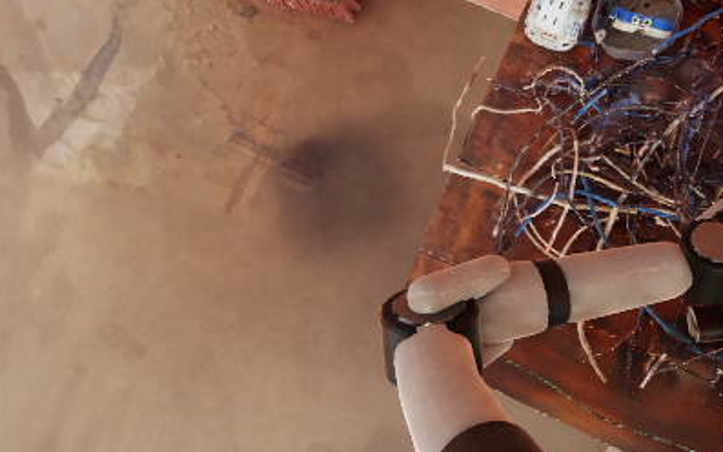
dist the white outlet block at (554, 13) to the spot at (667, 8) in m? 0.13
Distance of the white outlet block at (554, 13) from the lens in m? 1.48
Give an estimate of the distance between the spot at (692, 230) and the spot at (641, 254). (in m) 0.06
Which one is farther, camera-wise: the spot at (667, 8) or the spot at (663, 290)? spot at (667, 8)
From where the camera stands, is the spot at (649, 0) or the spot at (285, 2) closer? spot at (649, 0)
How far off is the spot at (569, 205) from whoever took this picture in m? 1.47
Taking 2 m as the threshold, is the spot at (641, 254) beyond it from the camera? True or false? false
